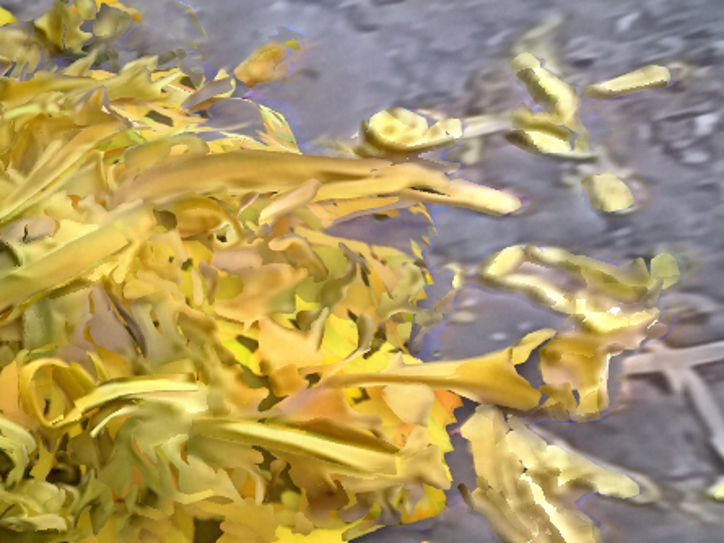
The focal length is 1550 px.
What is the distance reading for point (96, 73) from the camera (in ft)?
5.622

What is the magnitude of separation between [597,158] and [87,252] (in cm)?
68.2

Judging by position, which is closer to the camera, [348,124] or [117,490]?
[117,490]

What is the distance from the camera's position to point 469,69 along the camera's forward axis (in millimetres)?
1863

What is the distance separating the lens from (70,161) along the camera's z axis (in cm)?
142.4

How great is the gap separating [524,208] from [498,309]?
15.8 centimetres

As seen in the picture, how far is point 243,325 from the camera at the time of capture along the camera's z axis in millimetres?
1434

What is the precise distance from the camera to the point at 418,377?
1.452 metres

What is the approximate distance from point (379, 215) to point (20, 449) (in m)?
0.485

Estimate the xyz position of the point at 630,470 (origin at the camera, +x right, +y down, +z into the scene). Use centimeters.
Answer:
(25.9, 19.2, 149.7)

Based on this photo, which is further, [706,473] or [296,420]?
[706,473]

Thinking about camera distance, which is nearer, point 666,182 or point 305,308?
point 305,308

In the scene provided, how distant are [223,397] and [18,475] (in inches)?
7.28

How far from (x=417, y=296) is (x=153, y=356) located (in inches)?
13.16

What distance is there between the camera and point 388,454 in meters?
1.402

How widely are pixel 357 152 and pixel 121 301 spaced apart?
41.0 cm

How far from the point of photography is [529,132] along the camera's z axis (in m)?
1.792

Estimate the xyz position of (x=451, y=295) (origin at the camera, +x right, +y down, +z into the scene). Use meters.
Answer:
(0.092, 0.024, 1.599)

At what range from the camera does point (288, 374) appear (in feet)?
4.554

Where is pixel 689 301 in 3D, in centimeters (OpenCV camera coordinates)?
(35.0, 3.2, 166.0)

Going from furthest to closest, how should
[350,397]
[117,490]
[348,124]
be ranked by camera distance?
[348,124] → [350,397] → [117,490]

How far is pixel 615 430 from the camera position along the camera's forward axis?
152.7cm

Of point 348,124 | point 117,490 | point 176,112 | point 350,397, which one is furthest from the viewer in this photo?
point 348,124
